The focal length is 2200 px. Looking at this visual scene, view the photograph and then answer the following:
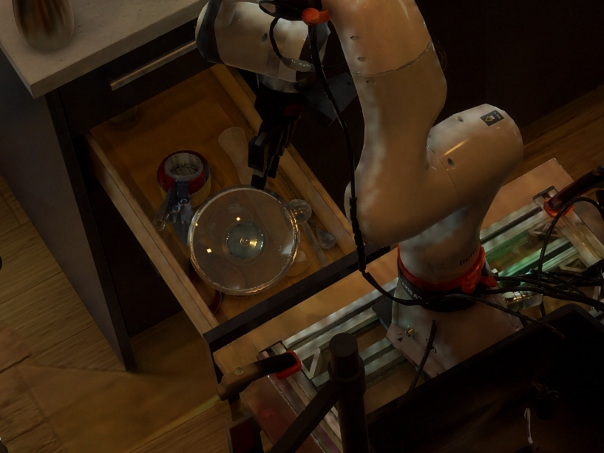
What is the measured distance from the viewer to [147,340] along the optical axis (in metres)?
4.065

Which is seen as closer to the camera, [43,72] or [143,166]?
[43,72]

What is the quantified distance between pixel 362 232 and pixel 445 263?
0.170 m

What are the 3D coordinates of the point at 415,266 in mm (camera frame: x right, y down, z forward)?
(153, 53, 2962)

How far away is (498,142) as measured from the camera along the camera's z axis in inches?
111.46

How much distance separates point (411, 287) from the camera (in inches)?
118.37

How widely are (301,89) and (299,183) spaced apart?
26.9 centimetres

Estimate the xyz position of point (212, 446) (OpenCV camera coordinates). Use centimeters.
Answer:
(-16.0, 39.3, 393.4)

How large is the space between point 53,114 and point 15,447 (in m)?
0.840

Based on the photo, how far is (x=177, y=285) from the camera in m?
3.355

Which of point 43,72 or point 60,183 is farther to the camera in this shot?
point 60,183

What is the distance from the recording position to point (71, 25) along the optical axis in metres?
3.273

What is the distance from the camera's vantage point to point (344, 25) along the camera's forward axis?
2.706m

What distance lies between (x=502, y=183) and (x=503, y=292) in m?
0.210

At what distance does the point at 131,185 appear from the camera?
3516mm

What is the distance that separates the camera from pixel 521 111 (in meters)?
4.091
